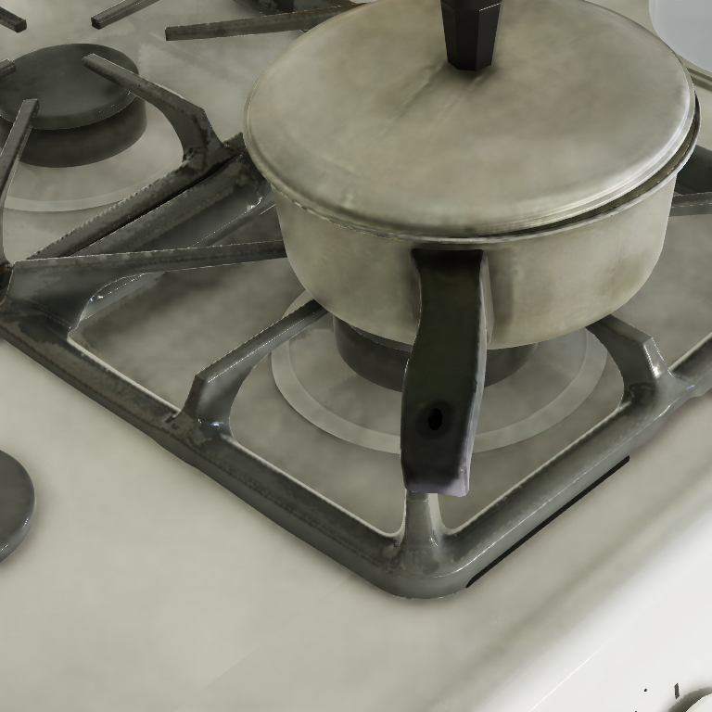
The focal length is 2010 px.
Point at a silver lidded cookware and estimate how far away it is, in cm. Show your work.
Position in the image: (558, 140)
Opposite edges: (242, 118), (692, 118)
Apparent span = 692 − 242 = 450 px
Actual span ≈ 15.7 cm
Depth = focal length × actual span ÷ apparent span = 2010 × 15.7 ÷ 450 = 70.1 cm
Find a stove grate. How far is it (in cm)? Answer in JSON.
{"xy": [69, 287], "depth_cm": 76.6}
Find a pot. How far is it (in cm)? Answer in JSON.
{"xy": [598, 247], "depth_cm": 68.0}
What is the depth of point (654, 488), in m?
0.688
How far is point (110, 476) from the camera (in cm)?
70.5
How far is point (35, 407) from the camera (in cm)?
73.6
